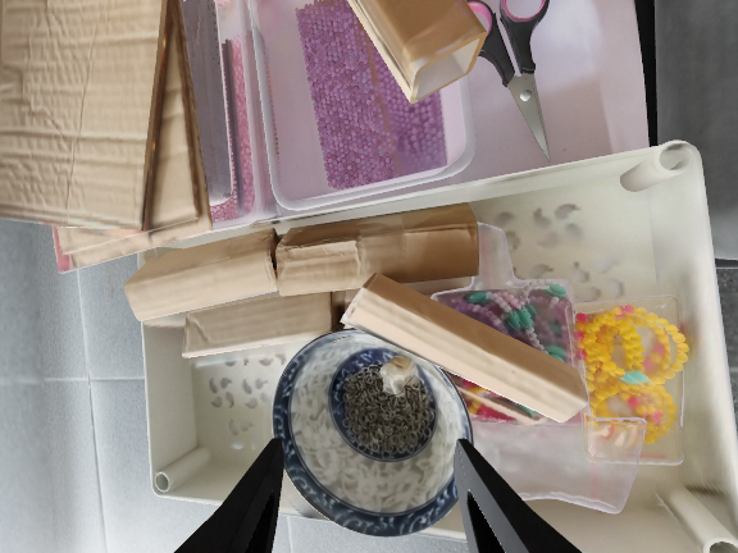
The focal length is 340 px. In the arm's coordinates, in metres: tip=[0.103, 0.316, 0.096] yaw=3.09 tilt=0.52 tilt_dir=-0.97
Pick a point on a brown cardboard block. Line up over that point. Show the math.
Brown cardboard block: at (379, 315)
Where the gripper would land: (415, 367)
Gap right in the image: about -0.009 m
Gap up in the image: about 0.041 m
Image right, in the arm's axes = (cos(yaw), sin(yaw)) = (cos(3.09), sin(3.09)) = (-0.999, 0.052)
Image up, in the arm's axes = (-sin(yaw), cos(yaw)) = (-0.052, -0.999)
Move = gap right * image right + gap up * image up = -0.009 * (-0.999, 0.052) + 0.041 * (-0.052, -0.999) = (0.007, -0.041) m
New position = tip + move = (0.103, 0.316) + (0.007, -0.041) = (0.110, 0.275) m
Length of the move = sqrt(0.007^2 + (-0.041)^2) = 0.042 m
Already lined up (within 0.02 m)? 0.042 >= 0.02, so no
